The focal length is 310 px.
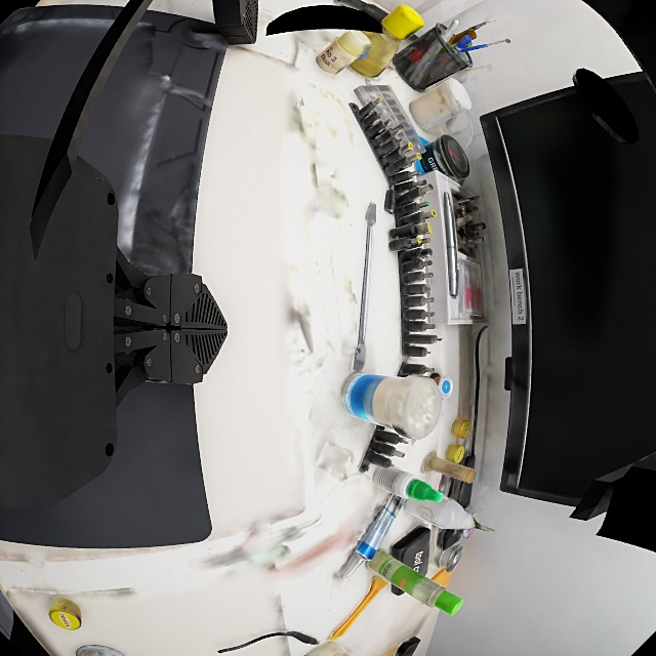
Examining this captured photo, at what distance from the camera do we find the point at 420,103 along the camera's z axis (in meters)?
0.35

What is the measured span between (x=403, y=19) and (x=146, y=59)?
0.924ft

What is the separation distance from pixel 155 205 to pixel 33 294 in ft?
0.57

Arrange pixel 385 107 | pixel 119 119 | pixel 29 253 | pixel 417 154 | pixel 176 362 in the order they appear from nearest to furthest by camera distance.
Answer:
1. pixel 29 253
2. pixel 176 362
3. pixel 119 119
4. pixel 417 154
5. pixel 385 107

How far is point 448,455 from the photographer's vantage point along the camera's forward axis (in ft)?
1.25

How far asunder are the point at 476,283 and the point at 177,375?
14.74 inches

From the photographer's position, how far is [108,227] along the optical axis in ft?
0.21

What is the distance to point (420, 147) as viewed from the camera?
0.35m

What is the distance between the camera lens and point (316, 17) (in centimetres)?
1.0

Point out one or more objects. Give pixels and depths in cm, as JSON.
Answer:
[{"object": "silver double ended spudger", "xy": [361, 358], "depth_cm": 29.3}, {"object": "mesh pen holder", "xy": [444, 55], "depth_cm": 30.0}, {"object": "small glue tube", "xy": [373, 535], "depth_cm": 28.8}, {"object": "green capped dropper bottle", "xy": [388, 483], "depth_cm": 28.5}, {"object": "small bottle", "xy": [337, 63], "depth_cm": 26.1}]

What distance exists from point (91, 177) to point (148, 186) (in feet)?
0.51

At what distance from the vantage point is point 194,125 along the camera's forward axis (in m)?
0.20

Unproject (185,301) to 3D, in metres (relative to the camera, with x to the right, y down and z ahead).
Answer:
(-0.072, -0.013, 0.143)

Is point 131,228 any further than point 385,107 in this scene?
No

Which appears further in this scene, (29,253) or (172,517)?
(172,517)

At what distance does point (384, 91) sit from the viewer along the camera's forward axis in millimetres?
317

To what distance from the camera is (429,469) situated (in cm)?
36.1

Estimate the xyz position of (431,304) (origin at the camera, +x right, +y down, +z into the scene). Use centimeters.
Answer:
(12.7, -2.8, 36.4)
